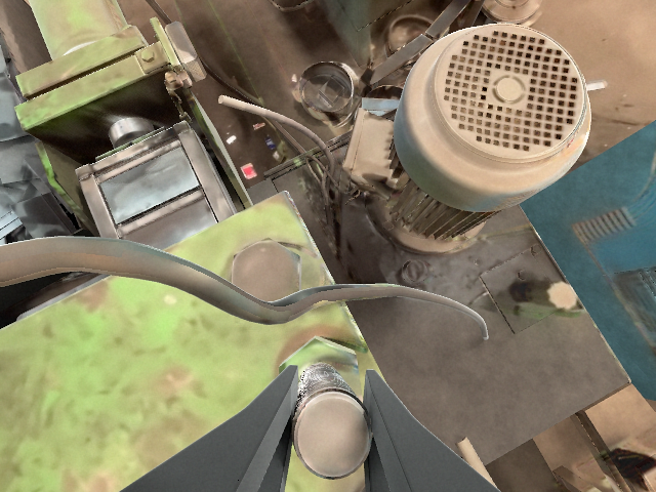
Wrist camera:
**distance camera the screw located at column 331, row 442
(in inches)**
The screw located at column 331, row 442 has a depth from the camera of 3.3 inches.

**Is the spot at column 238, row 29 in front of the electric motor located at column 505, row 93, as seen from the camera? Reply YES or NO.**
NO

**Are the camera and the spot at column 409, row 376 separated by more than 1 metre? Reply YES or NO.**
NO

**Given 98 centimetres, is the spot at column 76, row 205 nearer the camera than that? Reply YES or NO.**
YES

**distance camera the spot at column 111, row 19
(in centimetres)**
In camera coordinates, the spot at column 111, row 19 has a depth of 49.1 centimetres.

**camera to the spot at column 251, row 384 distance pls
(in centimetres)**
In camera coordinates, the spot at column 251, row 384 has a depth of 18.5 centimetres.

